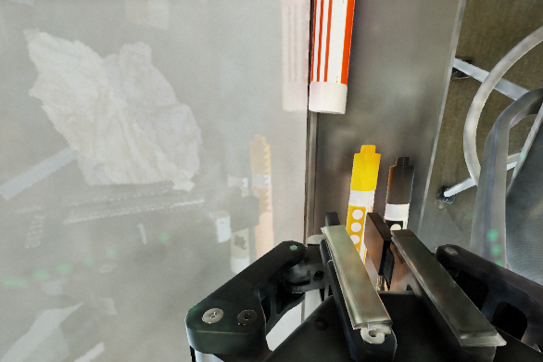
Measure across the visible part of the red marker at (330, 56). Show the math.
Real span ≈ 2.3 cm
Opposite edges: (312, 55), (349, 57)
Span in pixels = sqrt((349 - 312)^2 + (57 - 55)^2) = 37 px
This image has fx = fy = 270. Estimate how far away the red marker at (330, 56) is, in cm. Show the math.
Depth = focal length * real span / span in pixels = 270 * 2.3 / 37 = 16.8 cm
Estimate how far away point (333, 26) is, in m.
0.153
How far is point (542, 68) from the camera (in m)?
0.769
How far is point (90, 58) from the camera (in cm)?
6.4
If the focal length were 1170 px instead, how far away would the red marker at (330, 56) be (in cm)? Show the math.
Depth = focal length * real span / span in pixels = 1170 * 2.3 / 37 = 72.7 cm
